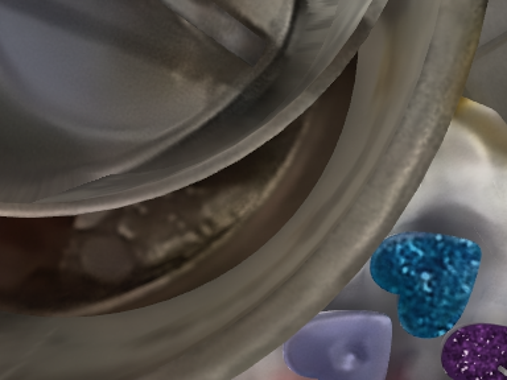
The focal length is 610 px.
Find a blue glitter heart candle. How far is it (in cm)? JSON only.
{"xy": [427, 300], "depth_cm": 20.7}
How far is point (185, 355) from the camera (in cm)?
8.0
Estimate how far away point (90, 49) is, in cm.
13.8
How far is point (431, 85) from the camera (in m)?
0.08
